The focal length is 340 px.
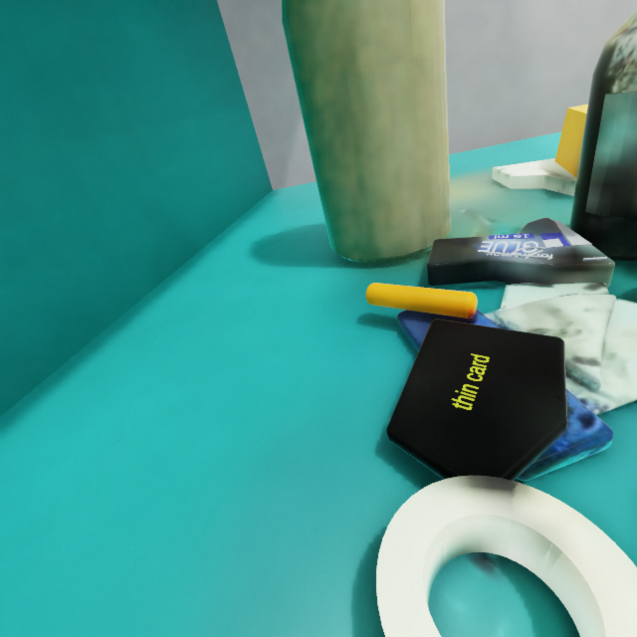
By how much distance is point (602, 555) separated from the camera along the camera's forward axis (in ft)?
0.230

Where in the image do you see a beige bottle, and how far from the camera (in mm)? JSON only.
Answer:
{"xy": [398, 174], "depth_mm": 211}

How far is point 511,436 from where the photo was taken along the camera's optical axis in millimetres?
101

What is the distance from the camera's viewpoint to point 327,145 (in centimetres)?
21.5

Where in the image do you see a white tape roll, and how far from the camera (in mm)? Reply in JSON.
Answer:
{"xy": [416, 535], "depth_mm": 81}

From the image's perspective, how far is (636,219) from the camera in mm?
170

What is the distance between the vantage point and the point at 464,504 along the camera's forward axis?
84mm

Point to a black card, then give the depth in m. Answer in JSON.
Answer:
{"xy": [499, 417], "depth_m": 0.108}

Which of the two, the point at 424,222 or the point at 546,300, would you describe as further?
the point at 424,222

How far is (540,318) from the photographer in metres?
0.152

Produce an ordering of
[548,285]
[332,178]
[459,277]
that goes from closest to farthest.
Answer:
[548,285] < [459,277] < [332,178]

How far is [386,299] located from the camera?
0.174 metres

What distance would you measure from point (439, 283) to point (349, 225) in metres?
0.074

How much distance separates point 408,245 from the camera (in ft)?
0.773

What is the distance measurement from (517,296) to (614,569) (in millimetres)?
132

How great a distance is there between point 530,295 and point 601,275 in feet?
0.101

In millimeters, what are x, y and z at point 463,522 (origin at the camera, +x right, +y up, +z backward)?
(35, -49, -83)

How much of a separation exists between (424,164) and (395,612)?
21.6 centimetres

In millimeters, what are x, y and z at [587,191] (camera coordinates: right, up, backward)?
(144, 68, -184)

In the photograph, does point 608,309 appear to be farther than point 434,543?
Yes
